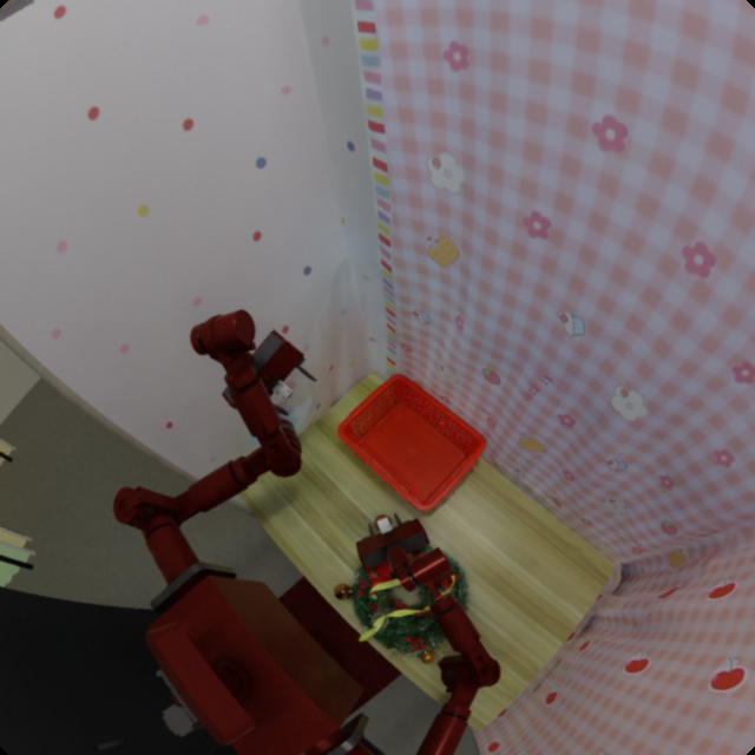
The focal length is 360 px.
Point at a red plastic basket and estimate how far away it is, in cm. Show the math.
Pixel: (396, 458)
Edges: (378, 476), (442, 404)
Apparent size = √((442 − 378)² + (476 − 404)²) = 96 px
Actual size ≈ 27.3 cm
Distance from the camera = focal length × actual size / apparent size = 360 × 27.3 / 96 = 102.4 cm
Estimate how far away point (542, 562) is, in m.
0.839
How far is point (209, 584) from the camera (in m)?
0.456
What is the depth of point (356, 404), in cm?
117.7
